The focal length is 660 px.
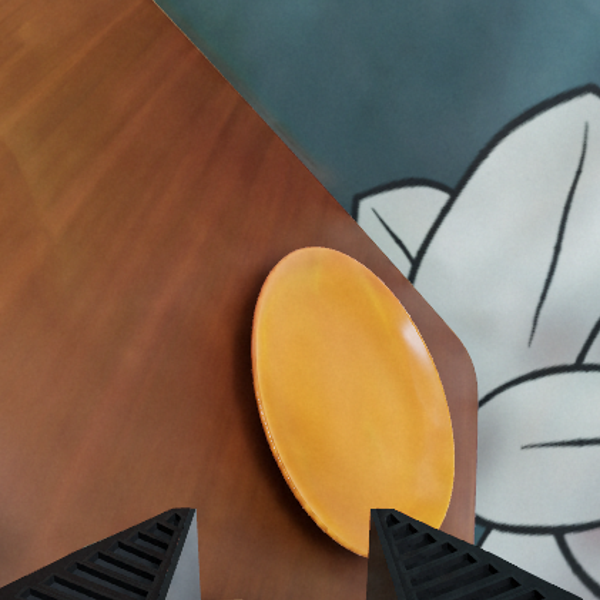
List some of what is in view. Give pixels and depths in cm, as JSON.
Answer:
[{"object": "orange plate", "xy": [334, 374], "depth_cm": 41.4}]

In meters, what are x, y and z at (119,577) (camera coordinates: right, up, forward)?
(-0.026, -0.043, 0.091)

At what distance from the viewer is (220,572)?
0.960ft

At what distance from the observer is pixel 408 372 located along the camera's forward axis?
474mm

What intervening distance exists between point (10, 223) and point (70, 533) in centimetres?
13.5

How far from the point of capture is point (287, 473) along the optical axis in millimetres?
320

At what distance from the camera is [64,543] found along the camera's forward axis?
0.239 metres

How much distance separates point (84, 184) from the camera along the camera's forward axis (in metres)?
0.313

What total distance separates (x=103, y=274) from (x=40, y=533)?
12.7 centimetres

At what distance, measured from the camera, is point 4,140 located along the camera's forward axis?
0.281 metres

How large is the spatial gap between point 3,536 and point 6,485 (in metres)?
0.020

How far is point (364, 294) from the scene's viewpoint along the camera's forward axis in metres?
0.460

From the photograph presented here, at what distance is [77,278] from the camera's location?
0.955 ft

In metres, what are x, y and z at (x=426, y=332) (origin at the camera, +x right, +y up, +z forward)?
(0.105, -0.029, 0.544)

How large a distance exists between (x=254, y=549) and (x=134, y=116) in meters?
0.245
